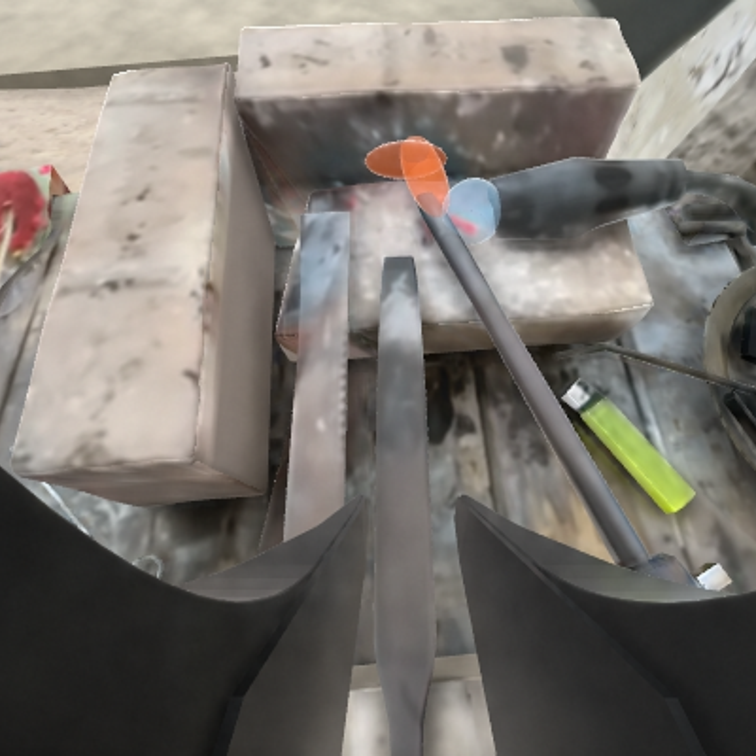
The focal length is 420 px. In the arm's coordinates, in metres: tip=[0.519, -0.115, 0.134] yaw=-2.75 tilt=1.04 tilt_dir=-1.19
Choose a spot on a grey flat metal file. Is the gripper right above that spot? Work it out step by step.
Grey flat metal file: pixel (403, 405)
Where the gripper would land: (405, 518)
Offset right in the picture: about -0.001 m
Offset up in the picture: about 0.046 m
Picture right, in the arm's axes = (cos(yaw), sin(yaw)) = (cos(-2.75), sin(-2.75)) = (-0.924, -0.382)
Picture up, in the arm's axes = (-sin(yaw), cos(yaw)) = (0.382, -0.924)
Move = offset right * picture right + offset up * picture up = -0.001 * (-0.924, -0.382) + 0.046 * (0.382, -0.924) = (0.018, -0.042) m
Target = tip + move = (0.519, -0.115) + (0.018, -0.042) = (0.537, -0.157) m
Distance to move = sqrt(0.018^2 + (-0.042)^2) = 0.046 m
Lined up (within 0.02 m)? 0.046 >= 0.02, so no
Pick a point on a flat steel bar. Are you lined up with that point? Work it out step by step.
Flat steel bar: pixel (327, 462)
Where the gripper would land: (405, 518)
Offset right in the picture: about -0.031 m
Offset up in the picture: about 0.022 m
Picture right, in the arm's axes = (cos(yaw), sin(yaw)) = (cos(-2.75), sin(-2.75)) = (-0.924, -0.382)
Picture up, in the arm's axes = (-sin(yaw), cos(yaw)) = (0.382, -0.924)
Move = offset right * picture right + offset up * picture up = -0.031 * (-0.924, -0.382) + 0.022 * (0.382, -0.924) = (0.037, -0.008) m
Target = tip + move = (0.519, -0.115) + (0.037, -0.008) = (0.556, -0.123) m
Distance to move = sqrt(0.037^2 + (-0.008)^2) = 0.038 m
Lined up (within 0.02 m)? 0.038 >= 0.02, so no
